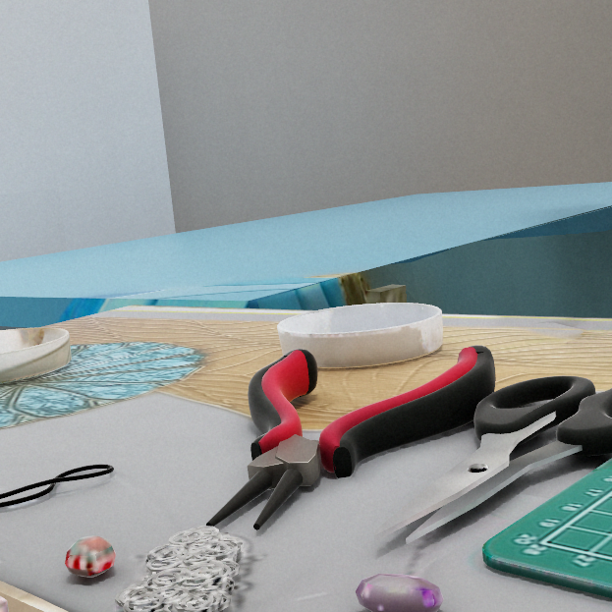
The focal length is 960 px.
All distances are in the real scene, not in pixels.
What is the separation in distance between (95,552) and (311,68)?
1.57 meters

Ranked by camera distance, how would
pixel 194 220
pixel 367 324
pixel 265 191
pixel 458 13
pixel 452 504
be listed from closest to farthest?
pixel 452 504, pixel 367 324, pixel 194 220, pixel 265 191, pixel 458 13

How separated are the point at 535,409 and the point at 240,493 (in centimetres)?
8.7

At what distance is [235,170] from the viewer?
154.4 cm

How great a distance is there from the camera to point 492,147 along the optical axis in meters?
2.23

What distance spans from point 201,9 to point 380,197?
558mm

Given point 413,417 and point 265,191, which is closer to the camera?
point 413,417

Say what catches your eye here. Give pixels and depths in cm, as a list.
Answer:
- purple bead [396,591]: 17.1 cm
- shallow oval container [54,349]: 42.6 cm
- black handled scissors [495,417]: 26.4 cm

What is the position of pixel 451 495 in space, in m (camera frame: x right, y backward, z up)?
(0.032, -0.216, -0.042)

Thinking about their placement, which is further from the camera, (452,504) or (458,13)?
(458,13)

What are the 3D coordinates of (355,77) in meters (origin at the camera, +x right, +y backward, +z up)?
(0.092, -1.799, 0.429)

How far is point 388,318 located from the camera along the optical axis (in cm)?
43.4

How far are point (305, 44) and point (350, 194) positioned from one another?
0.940 feet

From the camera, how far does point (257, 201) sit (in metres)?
1.59

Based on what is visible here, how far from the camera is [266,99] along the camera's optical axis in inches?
63.05

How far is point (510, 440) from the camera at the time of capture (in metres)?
0.25

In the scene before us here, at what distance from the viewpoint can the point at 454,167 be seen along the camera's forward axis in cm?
209.5

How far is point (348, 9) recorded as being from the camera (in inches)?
70.00
